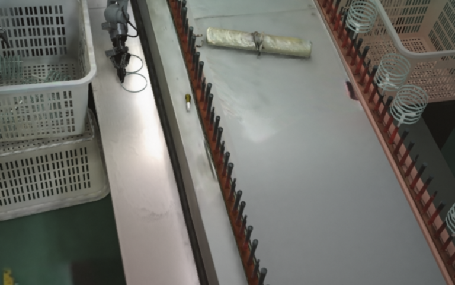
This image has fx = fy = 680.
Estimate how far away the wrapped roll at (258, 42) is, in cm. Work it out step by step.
Real size: about 43.8 cm
Endpoints: (206, 38), (312, 48)
Apparent size = sqrt((312 - 206)^2 + (48 - 38)^2) = 106 px
Depth = focal length * real size / apparent size = 680 * 43.8 / 106 = 281.0 cm
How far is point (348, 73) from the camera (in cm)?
281.2
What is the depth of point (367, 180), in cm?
249.7
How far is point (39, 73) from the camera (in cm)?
323.8
